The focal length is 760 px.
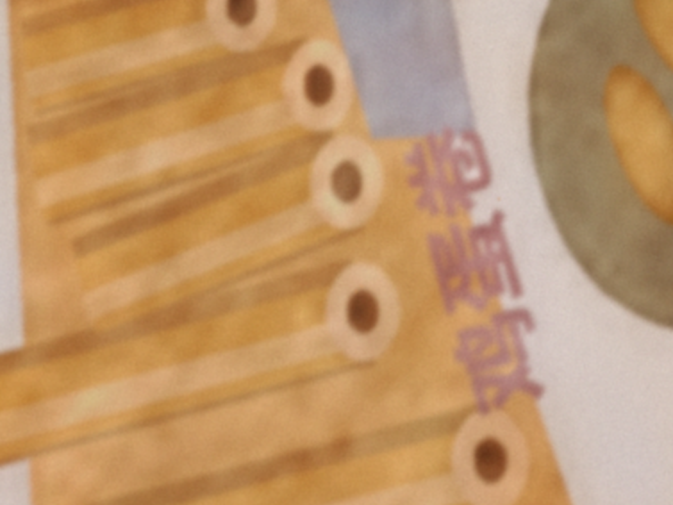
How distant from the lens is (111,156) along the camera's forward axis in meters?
0.107

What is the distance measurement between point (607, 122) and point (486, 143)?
18mm

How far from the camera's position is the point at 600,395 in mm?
105

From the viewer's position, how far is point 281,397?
4.15 inches

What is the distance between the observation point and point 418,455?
0.344ft

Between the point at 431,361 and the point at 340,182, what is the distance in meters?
0.028

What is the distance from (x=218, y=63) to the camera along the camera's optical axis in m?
0.107

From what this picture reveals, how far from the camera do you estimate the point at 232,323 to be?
0.348 feet

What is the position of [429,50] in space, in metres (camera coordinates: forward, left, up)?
(0.107, -0.013, 0.029)

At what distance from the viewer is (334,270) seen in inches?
4.17

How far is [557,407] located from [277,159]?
51mm

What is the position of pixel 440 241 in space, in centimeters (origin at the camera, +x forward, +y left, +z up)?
(10.6, -1.5, 0.2)

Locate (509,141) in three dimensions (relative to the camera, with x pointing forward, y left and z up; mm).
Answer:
(106, -25, 16)

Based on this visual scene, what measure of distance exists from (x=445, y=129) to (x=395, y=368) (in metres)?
0.034

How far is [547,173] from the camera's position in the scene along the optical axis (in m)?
0.106

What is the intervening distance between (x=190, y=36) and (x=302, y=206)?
1.17 inches

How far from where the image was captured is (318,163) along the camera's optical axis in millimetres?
107
